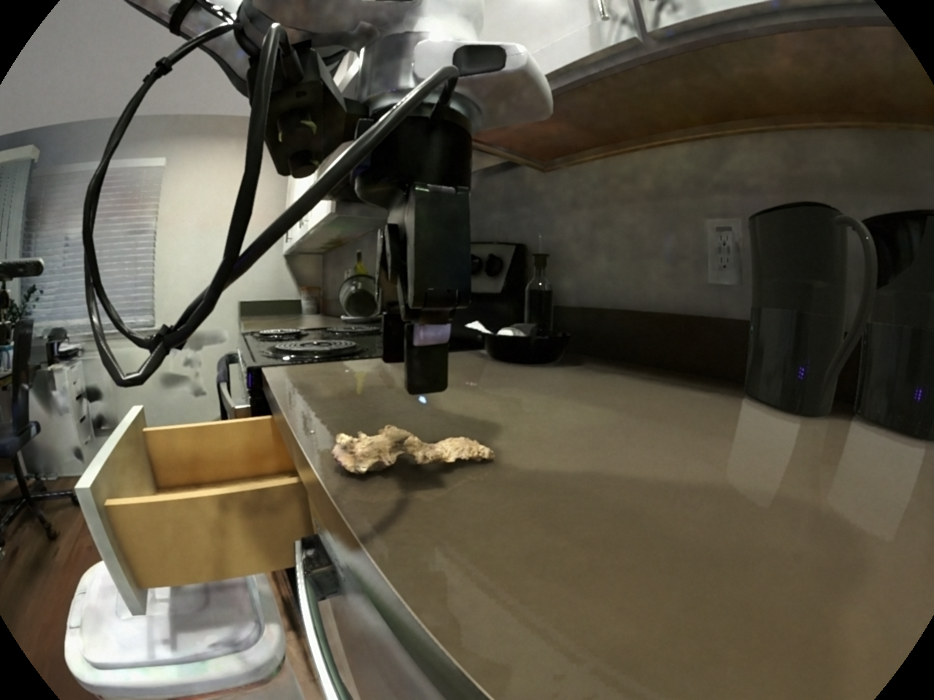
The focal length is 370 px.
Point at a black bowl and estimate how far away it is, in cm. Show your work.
Position in the image: (549, 348)
Edges: (484, 345), (566, 347)
Size in the image = √((566 - 484)² + (347 - 345)²) = 82 px
Real size ≈ 14.9 cm
Distance = focal length · real size / size in the image = 370 · 14.9 / 82 = 67.2 cm
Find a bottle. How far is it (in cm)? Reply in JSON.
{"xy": [535, 292], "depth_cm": 79.5}
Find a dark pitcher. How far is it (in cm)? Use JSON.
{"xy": [780, 354], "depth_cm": 33.5}
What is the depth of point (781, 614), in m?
0.082
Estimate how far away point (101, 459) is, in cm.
24.2
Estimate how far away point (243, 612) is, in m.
0.366
